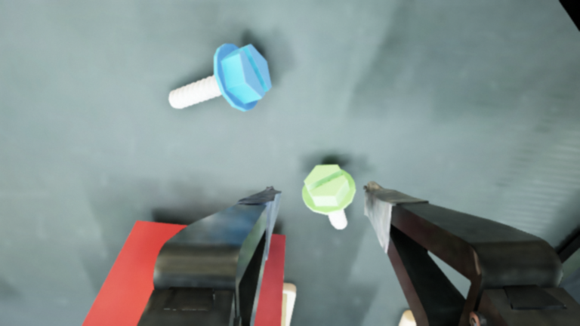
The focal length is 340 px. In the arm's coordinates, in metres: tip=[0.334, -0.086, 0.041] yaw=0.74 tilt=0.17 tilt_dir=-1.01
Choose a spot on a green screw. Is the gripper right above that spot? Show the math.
Green screw: pixel (320, 186)
Going straight down, the gripper lands at: (316, 124)
Error right in the picture ≈ 0.003 m
Error up in the picture ≈ -0.030 m
Picture right, in the arm's axes = (cos(yaw), sin(yaw)) = (cos(0.74), sin(0.74)) = (0.738, 0.674)
Picture up, in the arm's axes = (-sin(yaw), cos(yaw)) = (-0.674, 0.738)
Move = error right * picture right + error up * picture up = 0.003 * (0.738, 0.674) + (-0.030) * (-0.674, 0.738) = (0.022, -0.020) m
Goal = tip + move = (0.334, -0.086) + (0.022, -0.020) = (0.356, -0.106) m
Distance to move = sqrt(0.022^2 + (-0.020)^2) = 0.030 m
Lined up (within 0.02 m)? 0.030 >= 0.02, so no
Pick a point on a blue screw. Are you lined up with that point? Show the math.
Blue screw: pixel (248, 68)
Going straight down, the gripper lands at: (316, 124)
Error right in the picture ≈ -0.036 m
Error up in the picture ≈ 0.046 m
Picture right, in the arm's axes = (cos(yaw), sin(yaw)) = (cos(0.74), sin(0.74)) = (0.738, 0.674)
Picture up, in the arm's axes = (-sin(yaw), cos(yaw)) = (-0.674, 0.738)
Move = error right * picture right + error up * picture up = -0.036 * (0.738, 0.674) + 0.046 * (-0.674, 0.738) = (-0.058, 0.010) m
Goal = tip + move = (0.334, -0.086) + (-0.058, 0.010) = (0.276, -0.076) m
Distance to move = sqrt((-0.058)^2 + 0.010^2) = 0.059 m
Lined up (within 0.02 m)? 0.059 >= 0.02, so no
